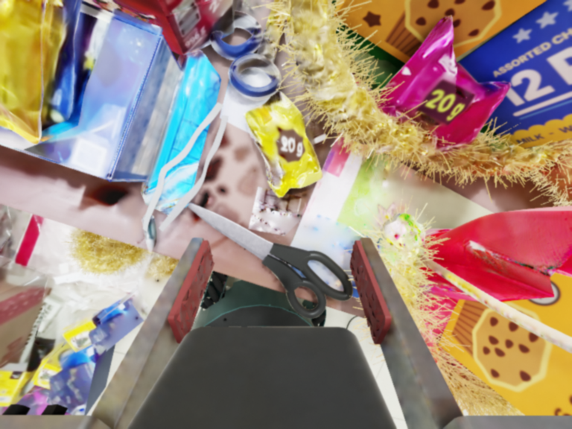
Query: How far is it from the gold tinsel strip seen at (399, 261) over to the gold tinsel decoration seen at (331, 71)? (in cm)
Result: 14.1 centimetres
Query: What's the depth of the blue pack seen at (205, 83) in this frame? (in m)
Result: 0.198 metres
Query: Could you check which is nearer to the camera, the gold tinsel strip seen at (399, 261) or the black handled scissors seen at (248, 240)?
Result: the gold tinsel strip
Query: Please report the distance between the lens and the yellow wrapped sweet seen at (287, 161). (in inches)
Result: 7.8 inches
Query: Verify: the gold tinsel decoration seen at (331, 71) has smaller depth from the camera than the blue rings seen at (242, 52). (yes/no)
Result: yes
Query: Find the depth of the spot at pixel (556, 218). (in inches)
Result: 3.9 inches
